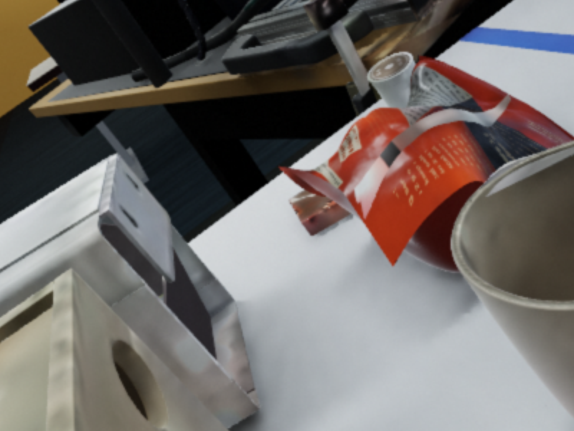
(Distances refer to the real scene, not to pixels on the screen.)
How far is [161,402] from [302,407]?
102 millimetres

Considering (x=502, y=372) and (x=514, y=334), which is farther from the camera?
(x=502, y=372)

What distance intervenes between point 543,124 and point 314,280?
176 mm

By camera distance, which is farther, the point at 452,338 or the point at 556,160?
the point at 452,338

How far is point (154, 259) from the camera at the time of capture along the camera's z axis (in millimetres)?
302

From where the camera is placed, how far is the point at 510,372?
0.886 feet

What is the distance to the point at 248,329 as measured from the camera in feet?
1.312

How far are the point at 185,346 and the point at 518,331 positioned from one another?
179 millimetres

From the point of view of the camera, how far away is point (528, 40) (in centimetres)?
50.5

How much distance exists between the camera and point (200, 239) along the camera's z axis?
21.42 inches

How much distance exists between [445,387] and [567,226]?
0.102 metres

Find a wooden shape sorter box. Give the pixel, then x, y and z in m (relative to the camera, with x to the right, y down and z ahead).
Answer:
(129, 410), at (-0.052, 0.065, 0.202)

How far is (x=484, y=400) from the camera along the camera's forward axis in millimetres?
267

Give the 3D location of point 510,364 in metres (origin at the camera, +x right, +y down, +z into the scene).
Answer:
(0.103, 0.068, 0.273)

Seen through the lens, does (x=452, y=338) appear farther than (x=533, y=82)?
No

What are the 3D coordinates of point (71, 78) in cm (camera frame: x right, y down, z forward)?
(-48.5, -30.8, 135.1)

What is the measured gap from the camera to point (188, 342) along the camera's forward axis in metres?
0.304

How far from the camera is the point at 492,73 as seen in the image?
494mm
